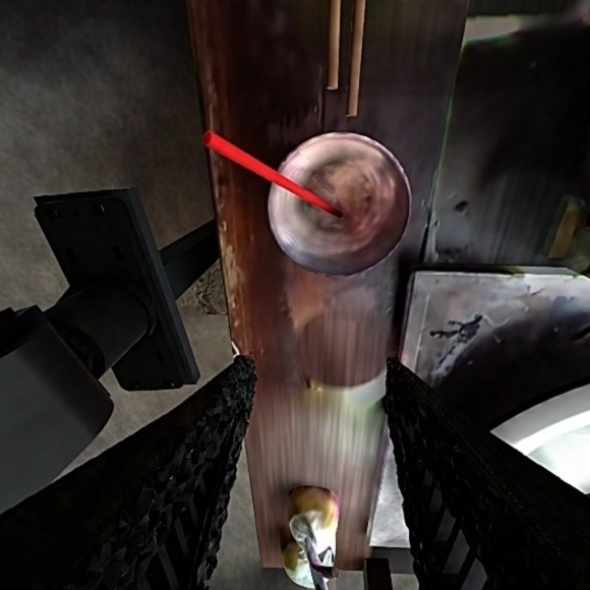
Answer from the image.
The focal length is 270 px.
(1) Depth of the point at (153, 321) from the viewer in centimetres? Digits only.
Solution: 26.5
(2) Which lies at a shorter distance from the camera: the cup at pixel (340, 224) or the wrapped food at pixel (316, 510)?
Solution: cup
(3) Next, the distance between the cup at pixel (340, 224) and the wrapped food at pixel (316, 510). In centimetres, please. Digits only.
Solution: 39.2
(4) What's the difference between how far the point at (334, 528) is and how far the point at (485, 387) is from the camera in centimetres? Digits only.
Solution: 11.7
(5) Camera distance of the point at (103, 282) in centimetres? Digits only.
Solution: 25.1
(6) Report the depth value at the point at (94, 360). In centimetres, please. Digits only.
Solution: 22.1
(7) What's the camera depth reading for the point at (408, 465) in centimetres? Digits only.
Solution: 7.7
